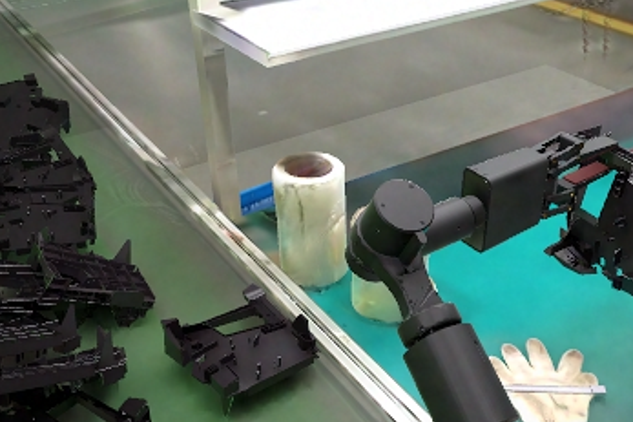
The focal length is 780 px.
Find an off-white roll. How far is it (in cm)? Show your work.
Location: (321, 192)
Edge pixels: (307, 151), (312, 286)
Size in the image = √((312 − 307)² + (286 − 151)²) = 135 px
Actual size ≈ 22.1 cm
Distance = focal length × actual size / size in the image = 780 × 22.1 / 135 = 127.7 cm
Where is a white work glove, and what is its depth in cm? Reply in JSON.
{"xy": [542, 410], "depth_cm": 105.4}
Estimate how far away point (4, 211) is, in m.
1.304
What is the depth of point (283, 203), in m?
1.234
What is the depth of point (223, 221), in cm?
141.5
